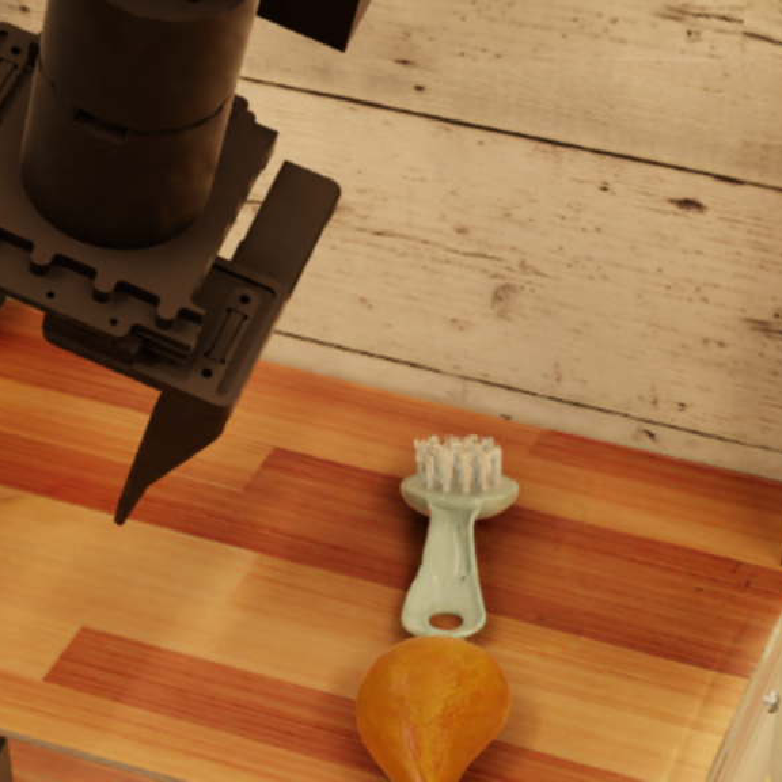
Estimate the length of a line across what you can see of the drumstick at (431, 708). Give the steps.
Real size: about 4.8 cm
Opposite edges: (356, 708), (509, 708)
Size in the image = 509 - 356 = 153 px
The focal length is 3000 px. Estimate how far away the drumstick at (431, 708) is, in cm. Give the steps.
Depth = focal length * real size / size in the image = 3000 * 4.8 / 153 = 94.1 cm
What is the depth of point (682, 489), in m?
1.06
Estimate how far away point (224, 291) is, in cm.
89.8
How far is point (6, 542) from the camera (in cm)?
103.5
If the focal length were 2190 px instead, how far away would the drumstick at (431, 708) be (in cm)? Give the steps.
Depth = focal length * real size / size in the image = 2190 * 4.8 / 153 = 68.7 cm
